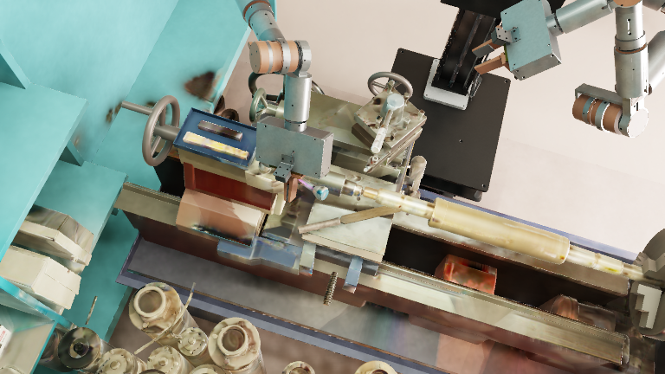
measured distance the metal lathe shaft located at (628, 271) to the surface at (344, 186):
0.64 m.
shallower of the handwheel located at (394, 76) and the cylinder workpiece located at (513, 235):
The cylinder workpiece.
distance from camera to the metal lathe shaft located at (628, 271):
1.28 m.
